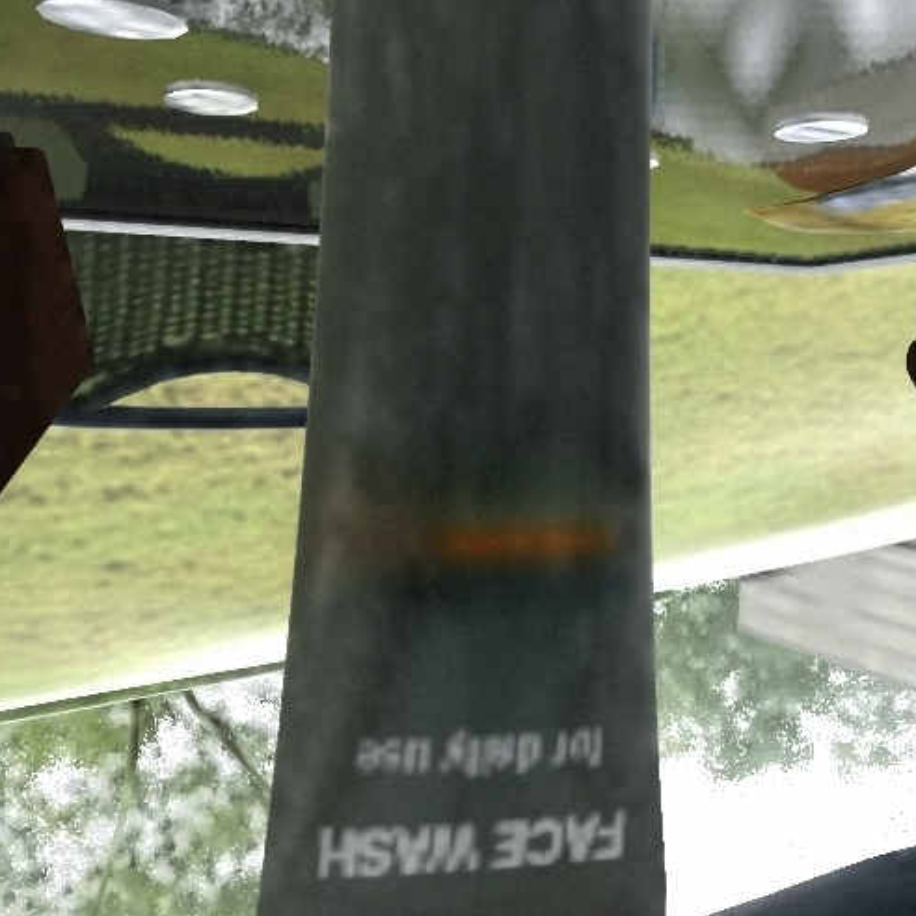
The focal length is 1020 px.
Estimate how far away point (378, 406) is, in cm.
10.8
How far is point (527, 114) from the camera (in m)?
0.101
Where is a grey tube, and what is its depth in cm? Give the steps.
Location: (518, 652)
Opposite edges: (309, 389), (649, 389)
Apparent size = 649 − 309 = 340 px
Real size ≈ 3.8 cm
Depth = focal length × real size / apparent size = 1020 × 3.8 / 340 = 11.4 cm
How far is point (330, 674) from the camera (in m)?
0.116
